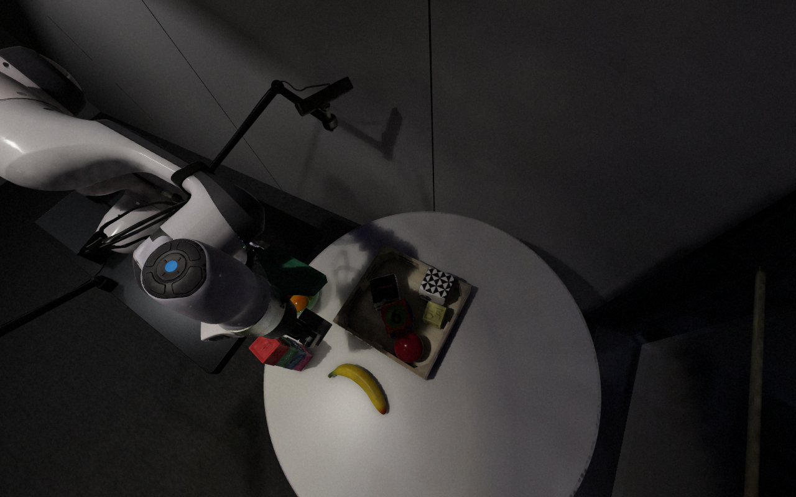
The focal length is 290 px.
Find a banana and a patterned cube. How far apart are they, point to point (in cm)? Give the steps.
Banana: at (378, 401), depth ~ 73.6 cm
Patterned cube: at (444, 286), depth ~ 80.4 cm
Difference across the image ~ 33.5 cm
Depth difference = 80.4 - 73.6 = 6.8 cm
Distance = sqrt(difference across the image**2 + depth difference**2) = sqrt(33.5**2 + 6.8**2) = 34.2 cm
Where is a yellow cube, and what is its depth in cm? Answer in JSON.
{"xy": [433, 309], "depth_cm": 80.6}
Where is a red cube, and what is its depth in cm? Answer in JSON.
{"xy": [273, 353], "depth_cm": 65.6}
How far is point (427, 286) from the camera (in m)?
0.811
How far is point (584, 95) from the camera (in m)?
0.768
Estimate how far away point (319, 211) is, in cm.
245.3
